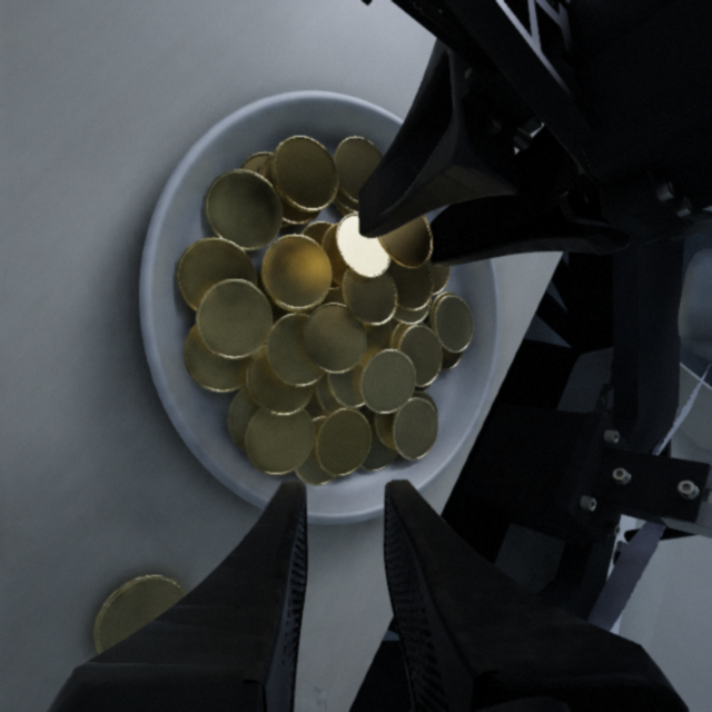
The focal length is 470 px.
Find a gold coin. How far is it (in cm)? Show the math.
Position in the image: (425, 362)
Edge pixels: (409, 327), (435, 379)
Apparent size = sqrt((435 - 409)^2 + (379 - 327)^2) = 58 px
True size ≈ 3.3 cm
Distance = focal length * true size / apparent size = 470 * 3.3 / 58 = 26.7 cm
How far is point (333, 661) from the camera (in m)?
0.238
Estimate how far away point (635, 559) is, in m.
0.335
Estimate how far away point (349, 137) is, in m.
0.232
